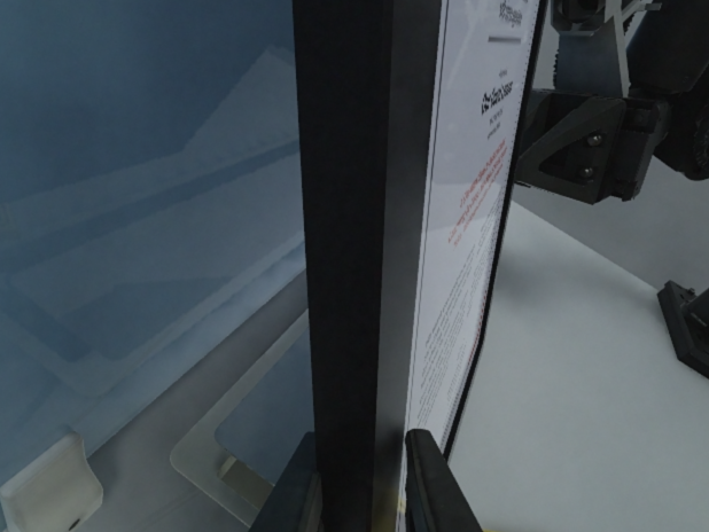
What's the camera-distance offset of point (113, 334) beyond point (34, 225)? Spell it out.
Sixty millimetres.
Estimate the distance from the camera to point (411, 206). Spell it out.
Sixty-two millimetres.
Next, the distance between point (372, 150) and point (273, 326). Spell it out.
Two hundred ninety-eight millimetres.
What's the distance to point (372, 150) from the camera position? Spell it out.
Forty-eight millimetres.
Camera distance of point (671, 159)? Spell it out.
Three hundred fifty-eight millimetres.
Can you see whether point (400, 437) or point (273, 326) is farther from the camera?
Point (273, 326).
If you stretched a string from point (671, 159) straight to point (400, 437), how long would it be? Spell it out.
Three hundred ninety-two millimetres.
